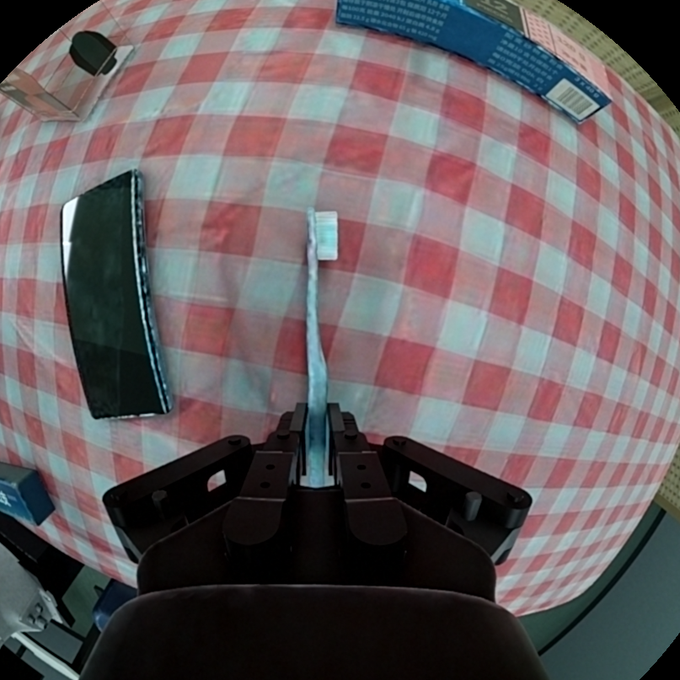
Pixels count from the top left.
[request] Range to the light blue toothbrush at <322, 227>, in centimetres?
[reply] Close to 12.9 cm.
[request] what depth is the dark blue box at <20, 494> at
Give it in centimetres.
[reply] The depth is 13.7 cm.
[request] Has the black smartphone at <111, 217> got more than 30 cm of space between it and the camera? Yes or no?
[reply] no
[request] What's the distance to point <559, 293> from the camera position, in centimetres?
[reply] 17.6 cm or so.
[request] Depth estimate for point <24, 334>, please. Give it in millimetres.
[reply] Around 154 mm.
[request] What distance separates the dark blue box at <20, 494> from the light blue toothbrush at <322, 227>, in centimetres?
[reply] Roughly 34.4 cm in a straight line.
